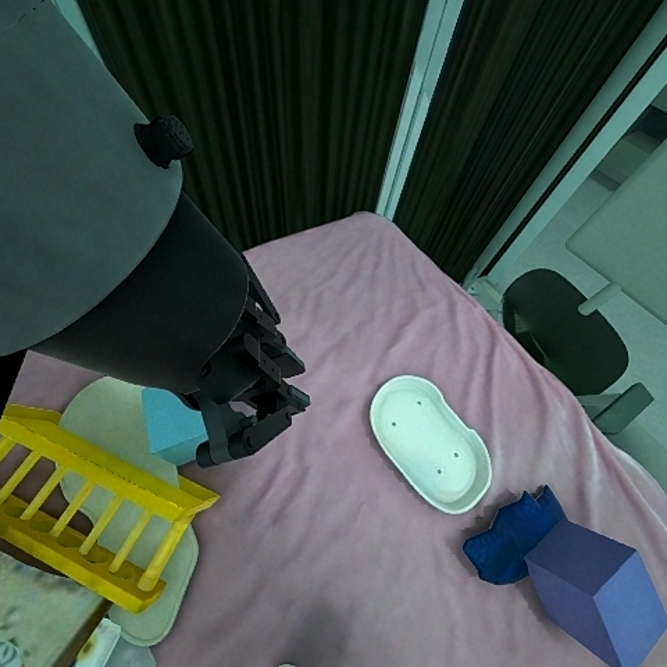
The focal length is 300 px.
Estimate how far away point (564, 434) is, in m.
0.42
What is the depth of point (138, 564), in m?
0.28
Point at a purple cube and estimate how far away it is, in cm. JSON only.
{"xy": [623, 596], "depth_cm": 25.6}
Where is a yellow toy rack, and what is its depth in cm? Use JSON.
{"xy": [14, 428], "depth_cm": 25.5}
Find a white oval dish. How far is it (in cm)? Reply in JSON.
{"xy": [450, 453], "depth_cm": 37.8}
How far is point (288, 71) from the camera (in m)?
0.58
